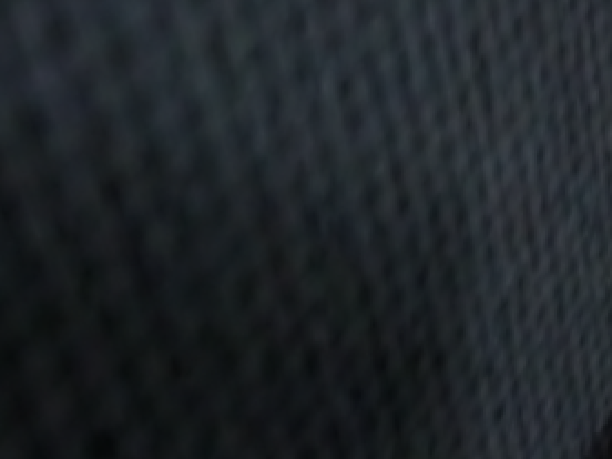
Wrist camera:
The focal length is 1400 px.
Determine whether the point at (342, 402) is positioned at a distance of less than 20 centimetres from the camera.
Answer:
Yes.
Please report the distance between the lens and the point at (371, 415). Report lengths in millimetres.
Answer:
Approximately 126 millimetres.
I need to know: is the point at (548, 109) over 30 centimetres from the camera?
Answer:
No.
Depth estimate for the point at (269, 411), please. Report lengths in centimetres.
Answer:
Approximately 11.1 centimetres.
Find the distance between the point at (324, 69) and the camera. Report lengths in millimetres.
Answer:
Approximately 111 millimetres.
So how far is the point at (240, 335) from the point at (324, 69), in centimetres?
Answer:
Approximately 2.2 centimetres.
